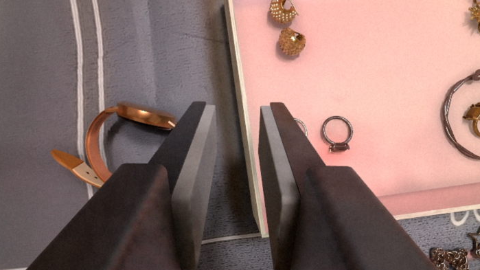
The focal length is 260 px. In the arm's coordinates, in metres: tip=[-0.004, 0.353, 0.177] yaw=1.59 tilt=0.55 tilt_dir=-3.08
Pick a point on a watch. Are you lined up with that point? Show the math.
Watch: pixel (165, 117)
Where the gripper would land: (240, 149)
Offset right in the image ≈ -0.044 m
Offset up in the image ≈ 0.016 m
Image right, in the arm's axes = (cos(yaw), sin(yaw)) = (cos(1.59), sin(1.59)) = (-0.019, 1.000)
Image up, in the arm's axes = (-sin(yaw), cos(yaw)) = (-1.000, -0.019)
Move = offset right * image right + offset up * image up = -0.044 * (-0.019, 1.000) + 0.016 * (-1.000, -0.019) = (-0.015, -0.044) m
New position = tip + move = (-0.004, 0.353) + (-0.015, -0.044) = (-0.019, 0.309) m
Length of the move = sqrt((-0.015)^2 + (-0.044)^2) = 0.046 m
Lined up (within 0.02 m)? 0.046 >= 0.02, so no
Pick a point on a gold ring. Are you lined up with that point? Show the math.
Gold ring: pixel (476, 110)
Where the gripper would land: (240, 149)
Offset right in the image ≈ 0.148 m
Offset up in the image ≈ 0.026 m
Image right, in the arm's axes = (cos(yaw), sin(yaw)) = (cos(1.59), sin(1.59)) = (-0.019, 1.000)
Image up, in the arm's axes = (-sin(yaw), cos(yaw)) = (-1.000, -0.019)
Move = offset right * image right + offset up * image up = 0.148 * (-0.019, 1.000) + 0.026 * (-1.000, -0.019) = (-0.029, 0.148) m
New position = tip + move = (-0.004, 0.353) + (-0.029, 0.148) = (-0.033, 0.501) m
Length of the move = sqrt((-0.029)^2 + 0.148^2) = 0.151 m
Lined up (within 0.02 m)? 0.151 >= 0.02, so no
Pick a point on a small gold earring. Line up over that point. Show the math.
Small gold earring: pixel (279, 9)
Where the gripper would land: (240, 149)
Offset right in the image ≈ 0.023 m
Offset up in the image ≈ 0.086 m
Image right, in the arm's axes = (cos(yaw), sin(yaw)) = (cos(1.59), sin(1.59)) = (-0.019, 1.000)
Image up, in the arm's axes = (-sin(yaw), cos(yaw)) = (-1.000, -0.019)
Move = offset right * image right + offset up * image up = 0.023 * (-0.019, 1.000) + 0.086 * (-1.000, -0.019) = (-0.086, 0.021) m
New position = tip + move = (-0.004, 0.353) + (-0.086, 0.021) = (-0.090, 0.374) m
Length of the move = sqrt((-0.086)^2 + 0.021^2) = 0.089 m
Lined up before the move (within 0.02 m)? 0.089 >= 0.02, so no
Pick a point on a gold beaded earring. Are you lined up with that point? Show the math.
Gold beaded earring: pixel (286, 40)
Where the gripper would land: (240, 149)
Offset right in the image ≈ 0.027 m
Offset up in the image ≈ 0.065 m
Image right, in the arm's axes = (cos(yaw), sin(yaw)) = (cos(1.59), sin(1.59)) = (-0.019, 1.000)
Image up, in the arm's axes = (-sin(yaw), cos(yaw)) = (-1.000, -0.019)
Move = offset right * image right + offset up * image up = 0.027 * (-0.019, 1.000) + 0.065 * (-1.000, -0.019) = (-0.066, 0.026) m
New position = tip + move = (-0.004, 0.353) + (-0.066, 0.026) = (-0.070, 0.379) m
Length of the move = sqrt((-0.066)^2 + 0.026^2) = 0.071 m
Lined up (within 0.02 m)? 0.071 >= 0.02, so no
